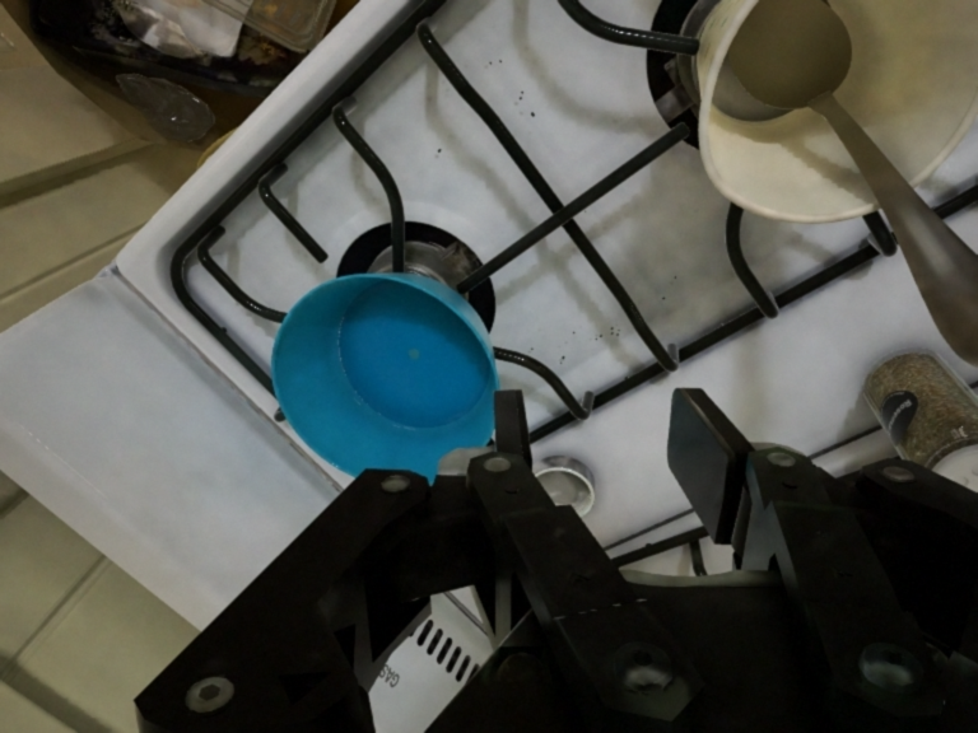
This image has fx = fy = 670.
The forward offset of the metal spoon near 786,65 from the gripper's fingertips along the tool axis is 15 cm.
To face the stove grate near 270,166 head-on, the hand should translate 14 cm left and 5 cm up.
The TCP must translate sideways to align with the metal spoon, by 10 cm right.
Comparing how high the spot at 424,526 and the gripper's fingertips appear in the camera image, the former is lower.
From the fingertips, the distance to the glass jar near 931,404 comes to 23 cm.
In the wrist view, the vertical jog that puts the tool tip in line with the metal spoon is 9 cm up.
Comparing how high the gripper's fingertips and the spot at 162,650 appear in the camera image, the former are higher.
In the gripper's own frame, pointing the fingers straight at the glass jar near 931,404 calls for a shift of 18 cm right and 5 cm down.
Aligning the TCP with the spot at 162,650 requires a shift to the left.
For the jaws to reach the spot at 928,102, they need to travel 13 cm right, 8 cm up and 9 cm forward.
